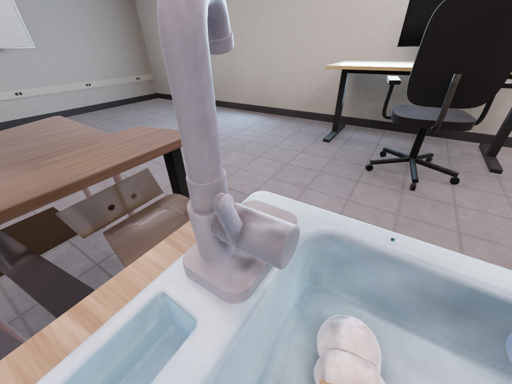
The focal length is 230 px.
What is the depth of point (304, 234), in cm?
18.3
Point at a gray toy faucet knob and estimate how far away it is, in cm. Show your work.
Pixel: (238, 233)
Edges: (242, 250), (260, 211)
Apparent span = √((260 - 242)² + (250 - 211)²) = 43 px
Real span ≈ 2.3 cm
Depth = focal length · real span / apparent span = 230 · 2.3 / 43 = 12.3 cm
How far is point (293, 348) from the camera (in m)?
0.163
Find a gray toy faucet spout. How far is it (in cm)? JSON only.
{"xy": [195, 105], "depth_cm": 9.8}
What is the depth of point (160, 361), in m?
0.143
